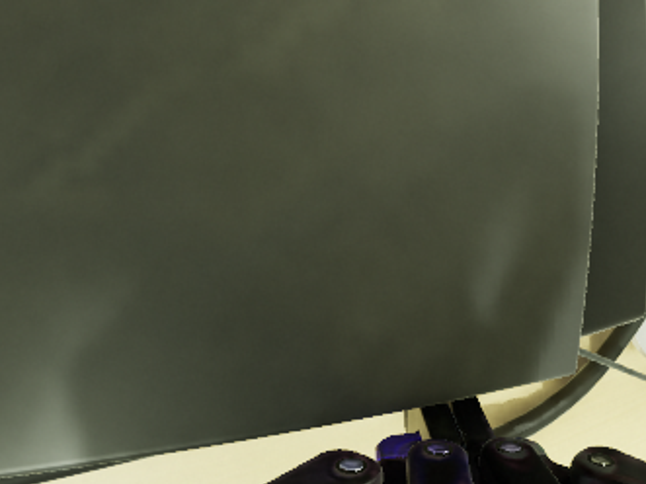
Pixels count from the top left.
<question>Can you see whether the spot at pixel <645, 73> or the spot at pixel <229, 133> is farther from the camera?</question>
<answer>the spot at pixel <645, 73></answer>
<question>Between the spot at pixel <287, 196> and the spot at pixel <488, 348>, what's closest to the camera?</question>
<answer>the spot at pixel <287, 196></answer>
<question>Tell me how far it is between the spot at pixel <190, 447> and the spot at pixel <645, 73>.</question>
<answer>about 188 mm</answer>
